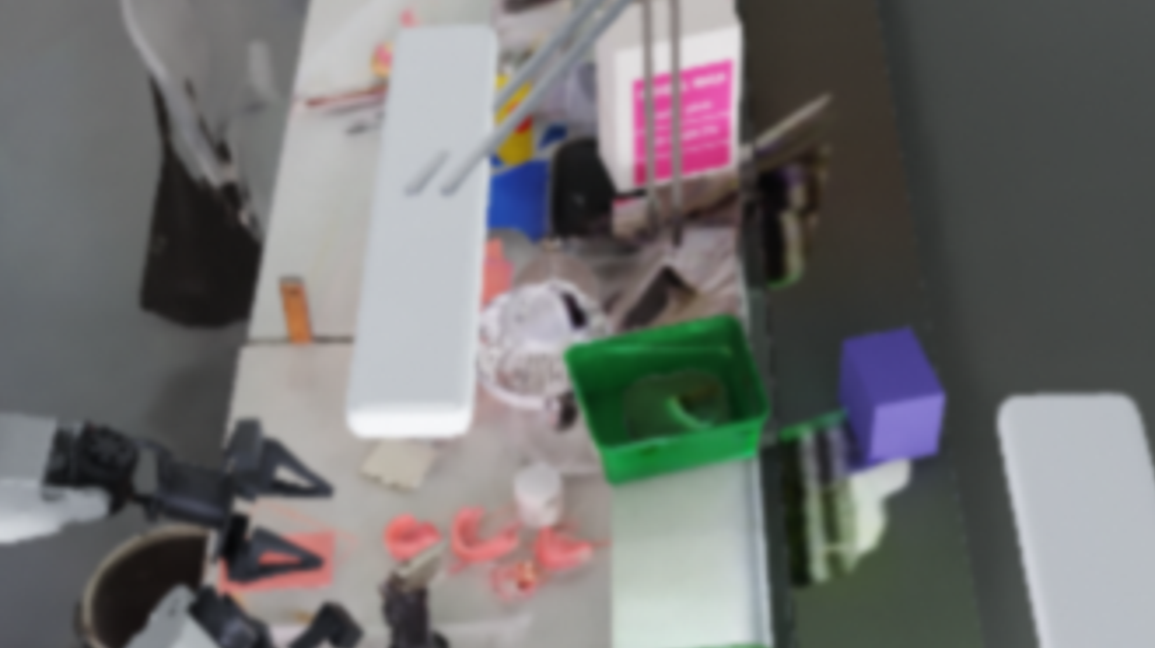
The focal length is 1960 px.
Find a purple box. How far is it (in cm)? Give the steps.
Location: (904, 390)
Edge pixels: (878, 333), (903, 458)
Size in the image = √((903 - 878)² + (458 - 333)²) = 127 px
True size ≈ 12.1 cm
Distance = focal length · true size / size in the image = 1960 · 12.1 / 127 = 186.7 cm
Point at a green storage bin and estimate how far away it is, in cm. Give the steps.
Location: (603, 380)
Edge pixels: (585, 416), (758, 379)
Size in the image = √((758 - 585)² + (416 - 379)²) = 177 px
True size ≈ 17.6 cm
Distance = focal length · true size / size in the image = 1960 · 17.6 / 177 = 194.9 cm
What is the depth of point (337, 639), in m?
1.779
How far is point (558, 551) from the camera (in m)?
2.005
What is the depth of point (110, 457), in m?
1.807
